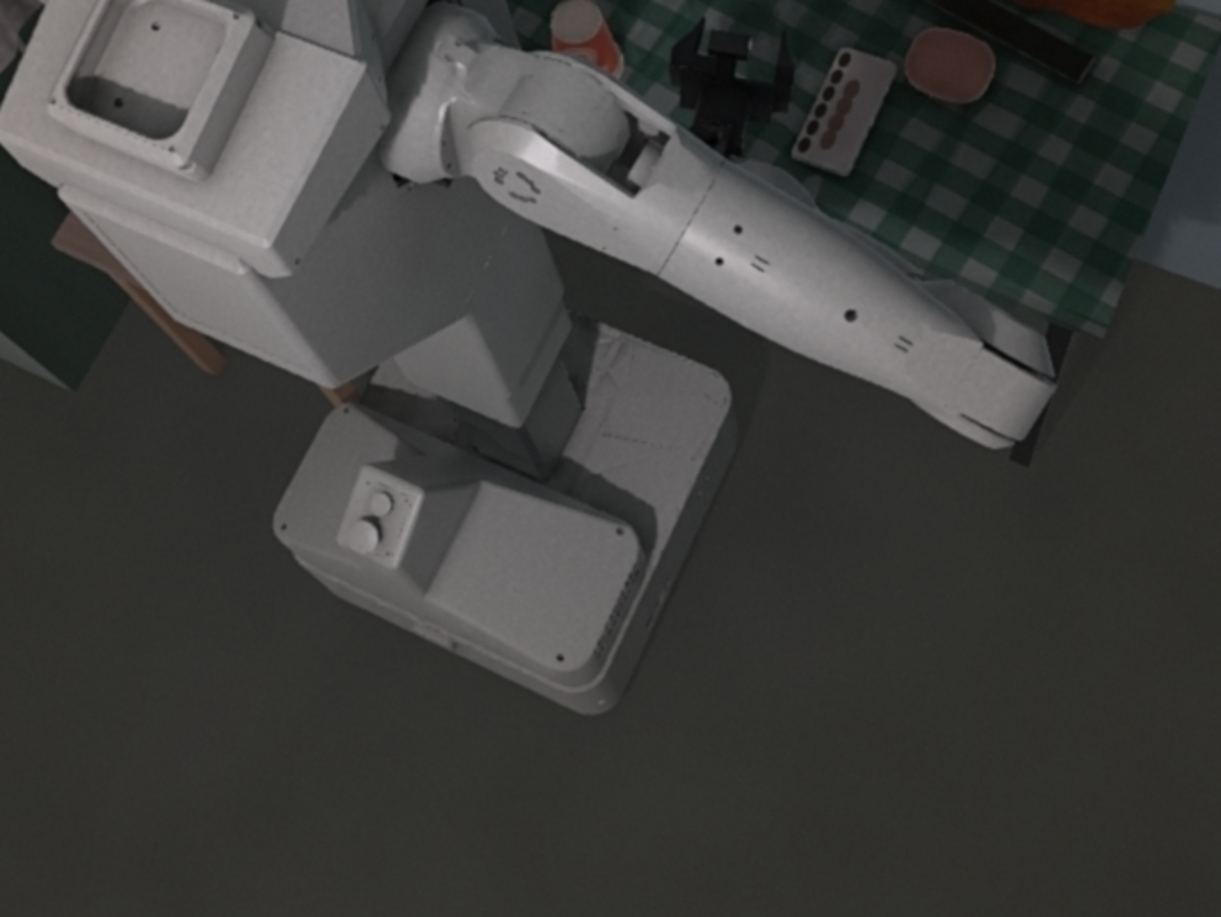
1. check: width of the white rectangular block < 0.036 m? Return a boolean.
false
